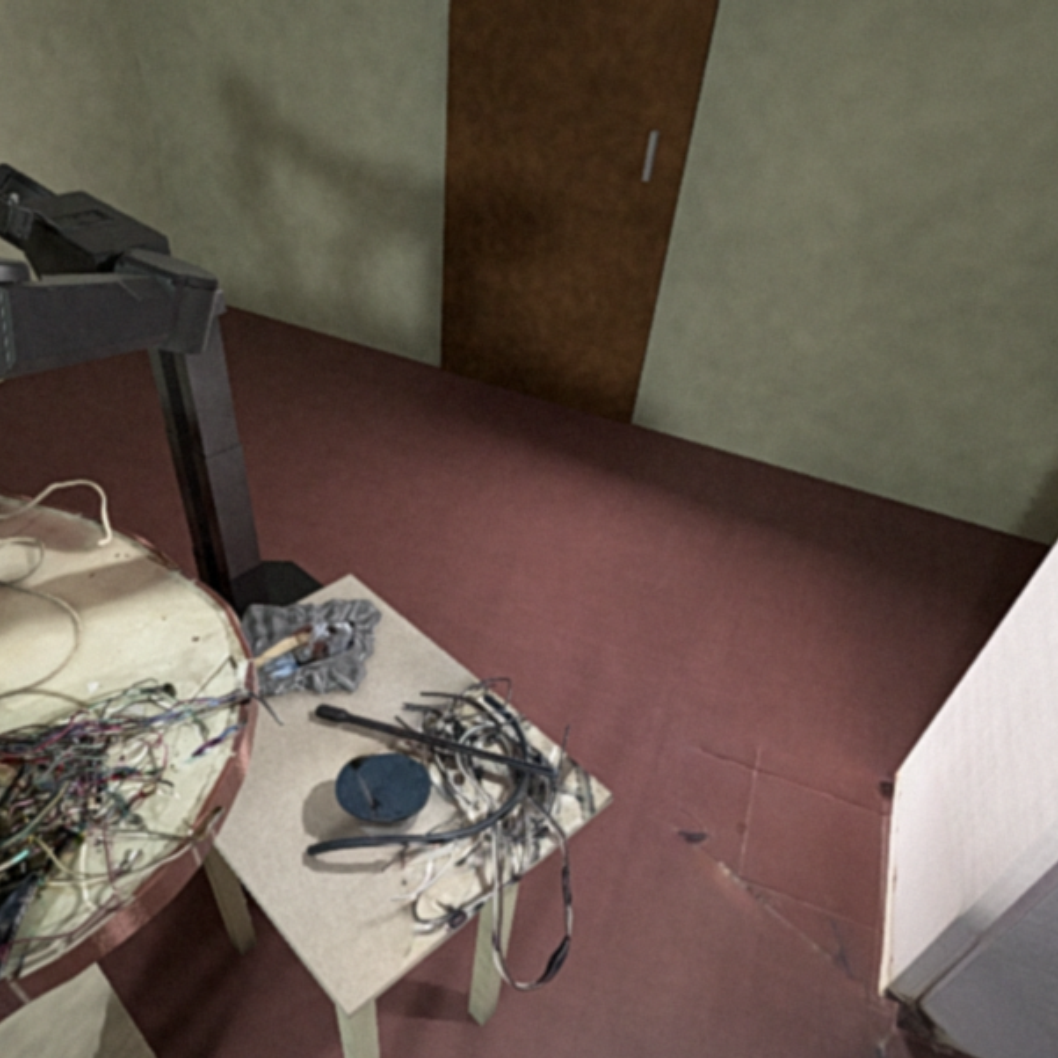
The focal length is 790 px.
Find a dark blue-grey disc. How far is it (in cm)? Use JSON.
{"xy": [368, 788], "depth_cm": 97.0}
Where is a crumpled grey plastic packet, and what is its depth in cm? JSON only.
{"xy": [317, 661], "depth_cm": 117.0}
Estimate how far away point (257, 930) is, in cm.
168.5
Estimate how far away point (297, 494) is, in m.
2.84
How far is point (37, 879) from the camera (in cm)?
60.4
